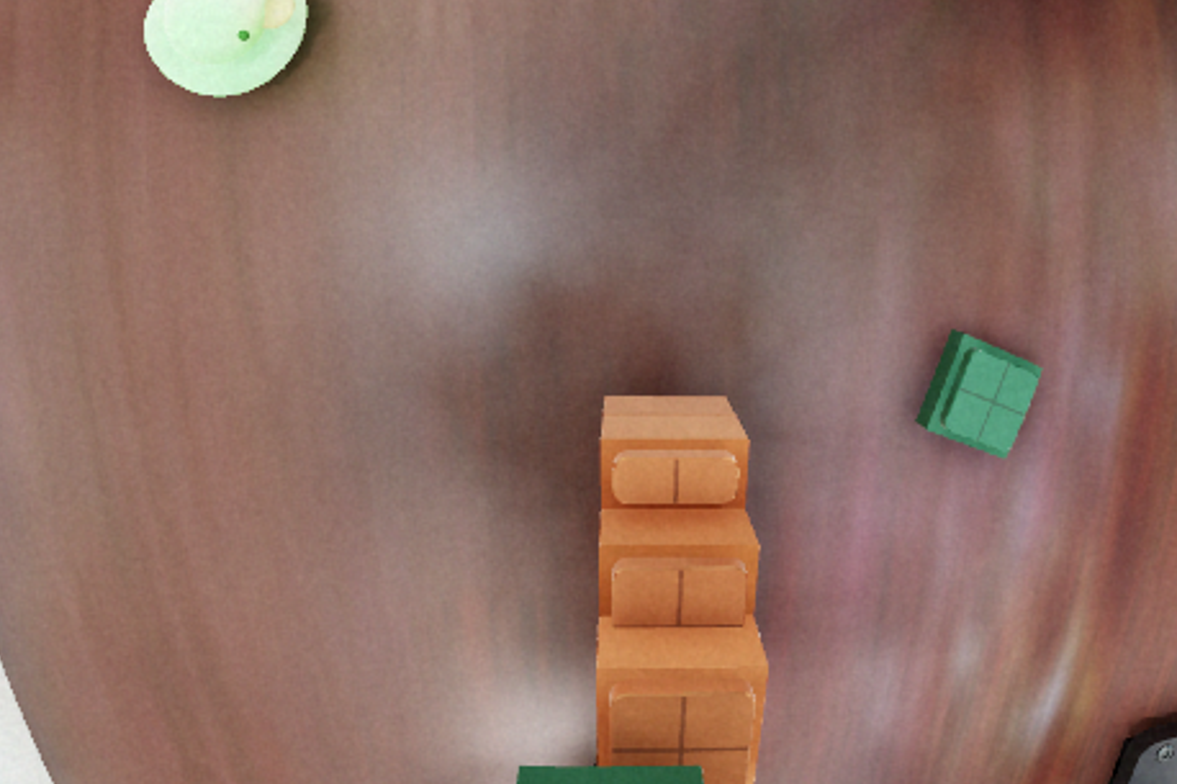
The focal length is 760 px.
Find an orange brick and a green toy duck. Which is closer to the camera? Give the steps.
Orange brick: at (715, 682), depth ≈ 13.2 cm
Green toy duck: at (250, 21), depth ≈ 15.8 cm
Comparison: 13.2 < 15.8
Closer to the camera: orange brick
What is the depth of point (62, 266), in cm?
21.4
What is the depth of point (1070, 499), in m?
0.232
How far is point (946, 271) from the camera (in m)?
0.211
